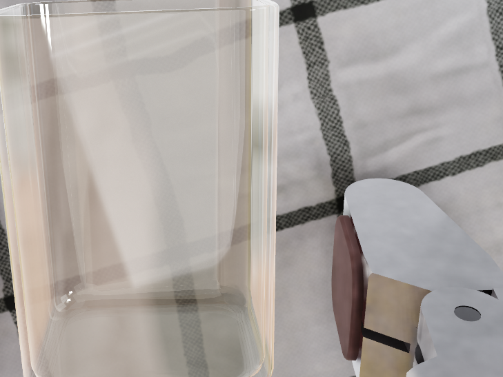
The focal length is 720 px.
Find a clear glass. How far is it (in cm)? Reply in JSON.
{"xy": [87, 191], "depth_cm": 15.9}
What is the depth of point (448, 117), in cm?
21.3
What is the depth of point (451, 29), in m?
0.208
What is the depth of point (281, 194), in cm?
21.9
